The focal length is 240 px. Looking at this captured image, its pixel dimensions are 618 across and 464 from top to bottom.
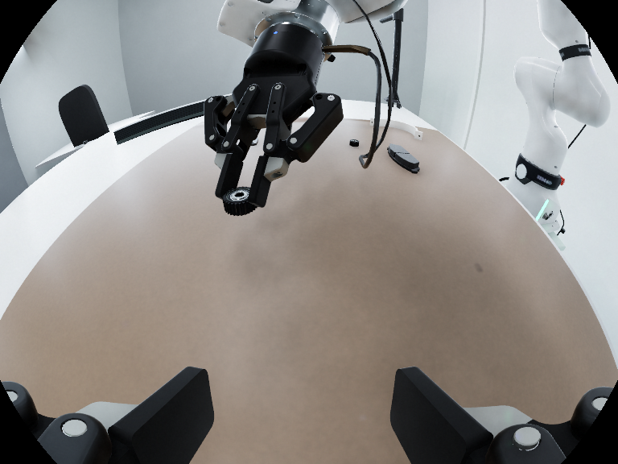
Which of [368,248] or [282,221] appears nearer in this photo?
[368,248]

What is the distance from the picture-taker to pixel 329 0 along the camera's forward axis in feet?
0.55

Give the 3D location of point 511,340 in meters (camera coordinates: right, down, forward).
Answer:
(0.177, 0.095, 0.137)

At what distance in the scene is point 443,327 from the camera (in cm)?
15.7

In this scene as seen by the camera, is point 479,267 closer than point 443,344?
No

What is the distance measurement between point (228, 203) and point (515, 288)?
29.3 cm

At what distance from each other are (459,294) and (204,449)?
234mm

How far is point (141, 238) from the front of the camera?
0.24 metres

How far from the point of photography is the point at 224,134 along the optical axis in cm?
20.7

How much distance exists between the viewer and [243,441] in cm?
9.7

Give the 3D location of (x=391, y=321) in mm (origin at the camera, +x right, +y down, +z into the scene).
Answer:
(64, 69, 166)

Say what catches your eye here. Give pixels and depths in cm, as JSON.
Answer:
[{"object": "black bearing gear", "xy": [242, 207], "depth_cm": 17.5}, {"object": "dark grey block", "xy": [394, 155], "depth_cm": 40.7}]

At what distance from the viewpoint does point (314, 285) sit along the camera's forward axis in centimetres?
19.4

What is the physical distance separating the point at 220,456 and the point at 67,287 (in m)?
0.25

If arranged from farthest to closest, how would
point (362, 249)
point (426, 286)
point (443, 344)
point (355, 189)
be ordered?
point (355, 189) → point (362, 249) → point (426, 286) → point (443, 344)

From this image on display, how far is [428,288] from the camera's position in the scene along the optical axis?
0.618 feet

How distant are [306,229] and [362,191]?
11.4cm

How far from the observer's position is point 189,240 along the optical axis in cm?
23.5
